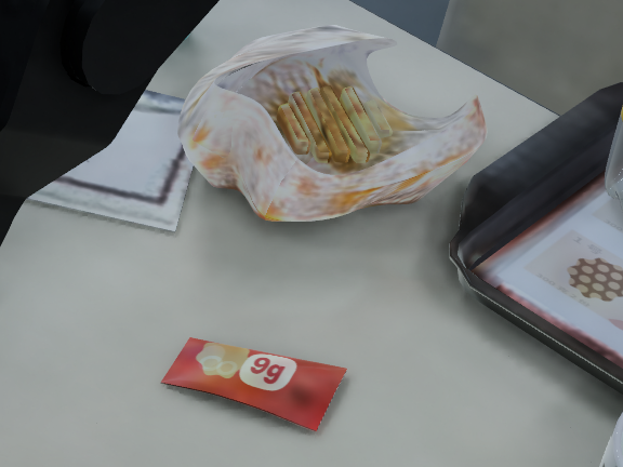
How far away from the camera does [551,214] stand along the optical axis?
34.46 inches

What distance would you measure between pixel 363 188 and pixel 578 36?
0.475m

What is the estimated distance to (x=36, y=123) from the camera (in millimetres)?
380

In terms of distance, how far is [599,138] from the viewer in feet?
2.999

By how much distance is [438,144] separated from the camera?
32.65 inches

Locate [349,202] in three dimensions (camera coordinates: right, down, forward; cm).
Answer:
(2.2, -1.7, 82.5)

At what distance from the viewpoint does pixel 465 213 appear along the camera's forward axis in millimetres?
840

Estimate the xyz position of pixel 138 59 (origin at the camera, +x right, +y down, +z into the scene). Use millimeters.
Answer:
(-45, -46, 387)

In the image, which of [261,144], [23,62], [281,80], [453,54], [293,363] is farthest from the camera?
[453,54]

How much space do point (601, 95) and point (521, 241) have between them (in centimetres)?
14.9

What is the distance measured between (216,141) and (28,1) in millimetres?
470

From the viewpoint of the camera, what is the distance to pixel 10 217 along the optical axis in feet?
1.364

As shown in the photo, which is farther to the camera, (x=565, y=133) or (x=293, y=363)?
(x=565, y=133)

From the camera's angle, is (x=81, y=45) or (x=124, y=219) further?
(x=124, y=219)

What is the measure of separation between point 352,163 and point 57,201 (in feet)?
0.559

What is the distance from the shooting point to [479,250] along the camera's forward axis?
0.840m

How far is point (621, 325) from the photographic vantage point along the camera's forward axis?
80.5cm
